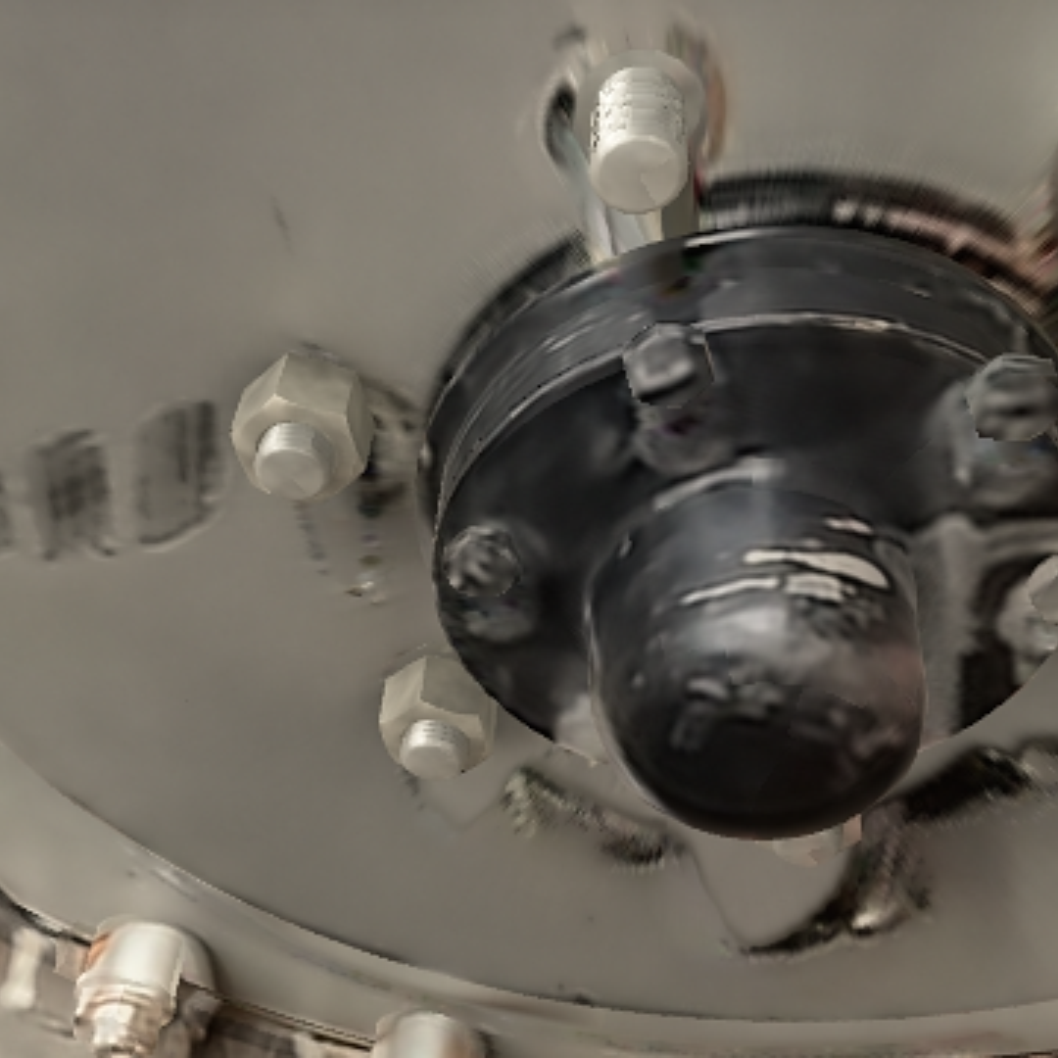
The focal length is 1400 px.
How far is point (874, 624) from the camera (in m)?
0.187
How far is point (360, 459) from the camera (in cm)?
22.4
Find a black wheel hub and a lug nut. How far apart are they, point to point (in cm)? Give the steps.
Black wheel hub: pixel (630, 577), depth ≈ 20.5 cm
Lug nut: pixel (342, 404), depth ≈ 22.0 cm
Gap in the image plane ≈ 5.0 cm
Depth gap = 22.0 - 20.5 = 1.5 cm
Straight-line distance = sqrt(gap in the image plane^2 + depth gap^2) = sqrt(5.0^2 + 1.5^2) = 5.2 cm
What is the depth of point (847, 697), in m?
0.184
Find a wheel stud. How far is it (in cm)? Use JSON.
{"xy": [650, 166], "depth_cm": 17.7}
